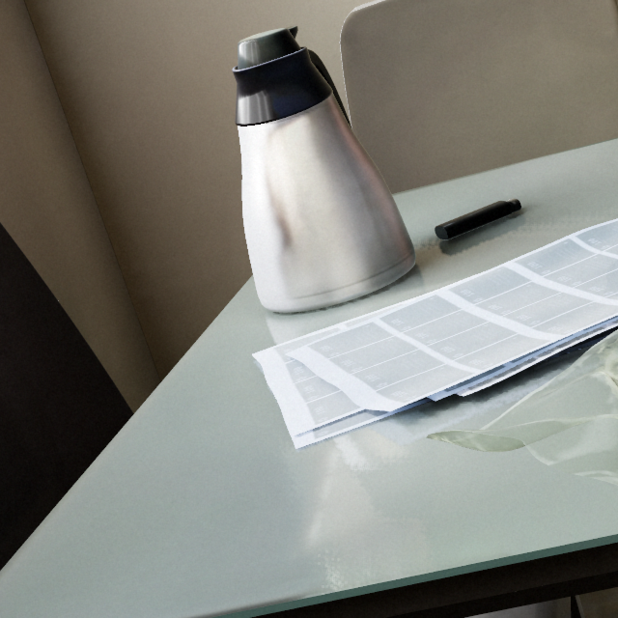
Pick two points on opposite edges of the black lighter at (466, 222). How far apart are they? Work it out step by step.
True span ≈ 8.0 cm
Endpoints: (436, 235), (519, 201)
Span in the image = sqrt((519 - 436)^2 + (235 - 201)^2) = 90 px
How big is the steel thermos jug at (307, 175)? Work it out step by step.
True span ≈ 19.5 cm
Endpoints: (274, 59), (344, 302)
Span in the image = sqrt((344 - 274)^2 + (302 - 59)^2) = 253 px
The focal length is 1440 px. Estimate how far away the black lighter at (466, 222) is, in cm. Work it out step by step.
Depth = focal length * true span / span in the image = 1440 * 8.0 / 90 = 128.0 cm
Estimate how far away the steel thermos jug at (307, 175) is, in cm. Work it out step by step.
Depth = focal length * true span / span in the image = 1440 * 19.5 / 253 = 111.0 cm
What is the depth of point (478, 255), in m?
1.167
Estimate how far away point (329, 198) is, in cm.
112.0
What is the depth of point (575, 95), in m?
1.782
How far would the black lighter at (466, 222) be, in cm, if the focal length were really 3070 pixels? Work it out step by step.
Depth = focal length * true span / span in the image = 3070 * 8.0 / 90 = 272.9 cm
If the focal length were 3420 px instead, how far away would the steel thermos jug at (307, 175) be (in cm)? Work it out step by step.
Depth = focal length * true span / span in the image = 3420 * 19.5 / 253 = 263.6 cm
